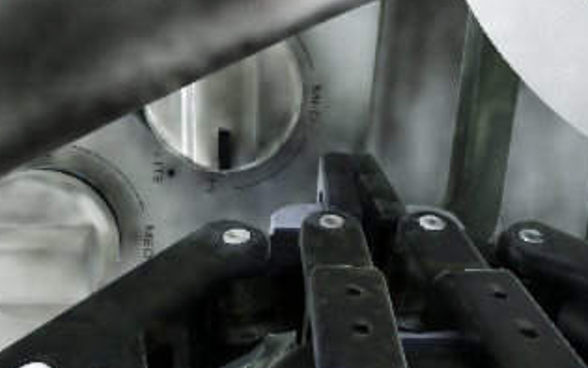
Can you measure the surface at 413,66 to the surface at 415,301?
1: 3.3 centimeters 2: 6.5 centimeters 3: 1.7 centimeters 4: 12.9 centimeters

4

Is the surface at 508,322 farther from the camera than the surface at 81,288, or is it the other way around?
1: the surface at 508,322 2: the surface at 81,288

2

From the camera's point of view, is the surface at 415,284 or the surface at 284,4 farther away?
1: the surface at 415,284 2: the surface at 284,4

1

